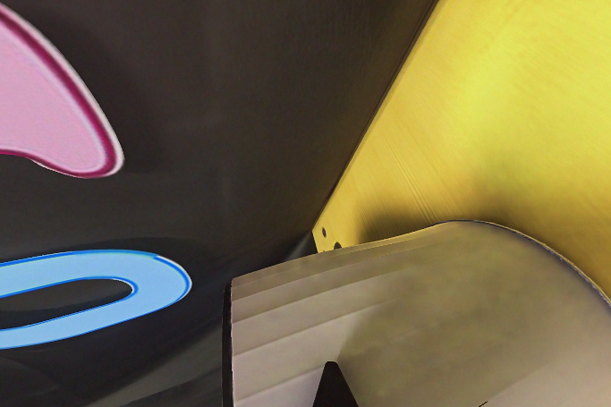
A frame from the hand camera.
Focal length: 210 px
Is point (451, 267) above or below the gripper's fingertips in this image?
In the image, point (451, 267) is above the gripper's fingertips.
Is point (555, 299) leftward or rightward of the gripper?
Right!
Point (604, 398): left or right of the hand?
Hmm, right.
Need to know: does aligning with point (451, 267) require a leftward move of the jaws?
No
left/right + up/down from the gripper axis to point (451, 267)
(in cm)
Move 9.1 centimetres to the right and 2.1 centimetres up.
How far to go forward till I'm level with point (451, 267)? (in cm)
6.5 centimetres in the pointing direction.
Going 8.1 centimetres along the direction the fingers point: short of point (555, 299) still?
No
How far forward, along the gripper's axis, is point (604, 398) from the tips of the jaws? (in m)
Roughly 0.026 metres.
